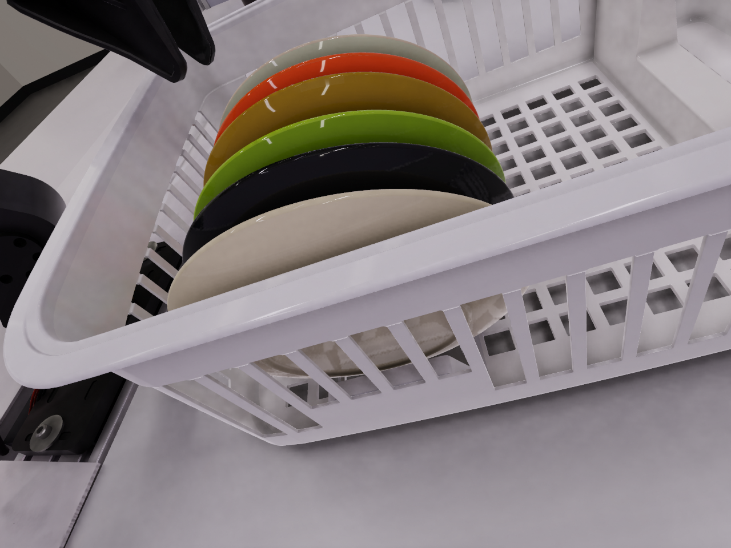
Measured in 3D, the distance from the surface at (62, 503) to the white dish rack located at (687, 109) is forty-five centimetres.
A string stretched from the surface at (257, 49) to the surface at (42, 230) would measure twenty centimetres.
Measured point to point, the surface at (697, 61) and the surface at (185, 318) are thirty-three centimetres apart.
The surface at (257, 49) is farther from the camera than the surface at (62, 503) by six centimetres.
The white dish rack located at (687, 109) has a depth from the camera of twenty-six centimetres.
